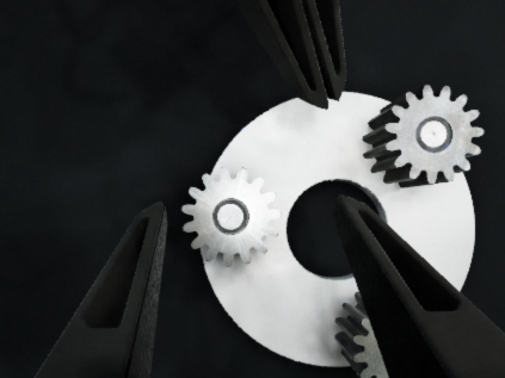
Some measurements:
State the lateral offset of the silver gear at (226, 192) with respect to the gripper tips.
0.8 centimetres left, approximately.
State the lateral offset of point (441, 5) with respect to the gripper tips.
10.5 centimetres right, approximately.
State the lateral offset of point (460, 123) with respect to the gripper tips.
9.1 centimetres right, approximately.
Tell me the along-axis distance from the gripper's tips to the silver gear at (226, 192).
Still 2.4 centimetres.
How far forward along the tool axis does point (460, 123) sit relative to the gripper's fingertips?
Around 4.0 centimetres to go.
